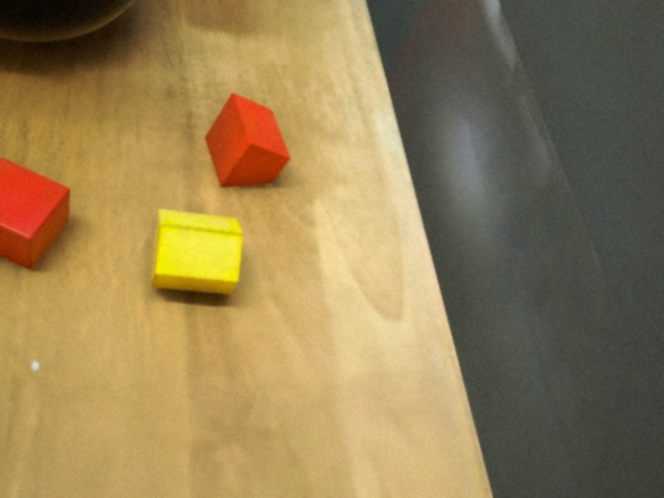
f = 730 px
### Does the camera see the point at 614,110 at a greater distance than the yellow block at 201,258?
Yes

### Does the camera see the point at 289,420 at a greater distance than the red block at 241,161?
No

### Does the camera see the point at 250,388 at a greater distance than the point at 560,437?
No

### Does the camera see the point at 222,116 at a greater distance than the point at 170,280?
Yes

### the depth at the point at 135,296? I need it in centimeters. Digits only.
36.9

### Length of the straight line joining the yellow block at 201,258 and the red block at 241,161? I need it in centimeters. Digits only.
7.7

